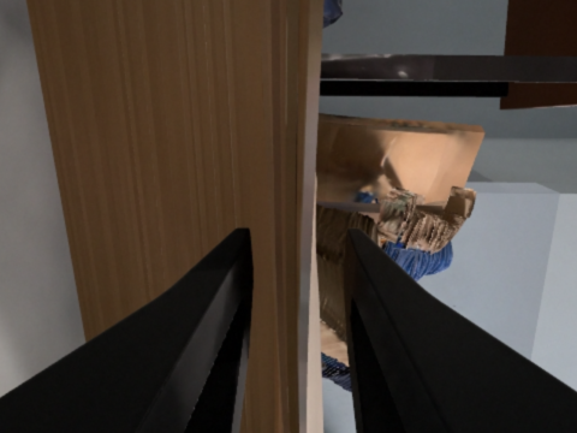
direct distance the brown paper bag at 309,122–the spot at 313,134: 0.2 centimeters
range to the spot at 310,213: 6.8 centimeters
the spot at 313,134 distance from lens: 6.1 centimeters
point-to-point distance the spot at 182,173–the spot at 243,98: 3.2 centimeters
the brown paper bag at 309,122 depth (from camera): 6.0 centimeters
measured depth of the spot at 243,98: 10.2 centimeters
